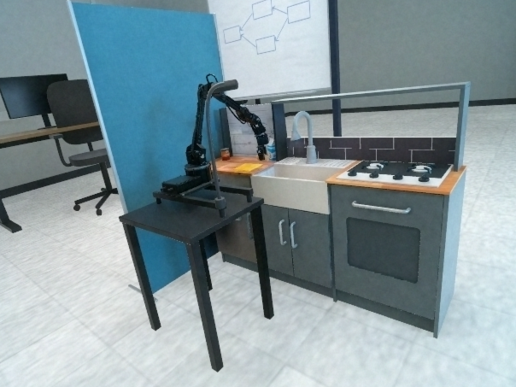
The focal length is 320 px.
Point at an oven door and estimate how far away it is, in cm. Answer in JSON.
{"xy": [395, 231], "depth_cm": 107.0}
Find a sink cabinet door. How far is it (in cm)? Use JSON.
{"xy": [318, 234], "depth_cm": 126.2}
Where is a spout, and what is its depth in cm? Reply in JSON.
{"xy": [294, 136], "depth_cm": 132.4}
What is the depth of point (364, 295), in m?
1.226
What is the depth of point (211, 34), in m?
1.642
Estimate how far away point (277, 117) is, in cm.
147.5
